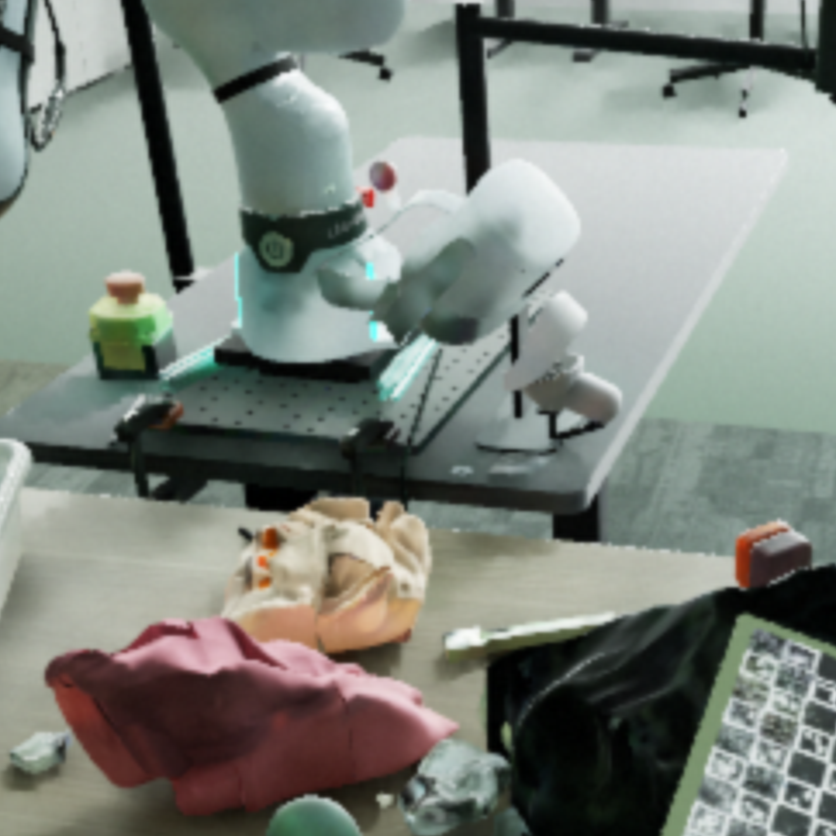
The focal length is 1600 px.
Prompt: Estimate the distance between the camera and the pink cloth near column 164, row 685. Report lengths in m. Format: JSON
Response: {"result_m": 1.022}

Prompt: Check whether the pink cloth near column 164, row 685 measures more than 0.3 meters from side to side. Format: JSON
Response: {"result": false}

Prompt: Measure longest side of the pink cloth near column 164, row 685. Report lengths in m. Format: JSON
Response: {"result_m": 0.255}

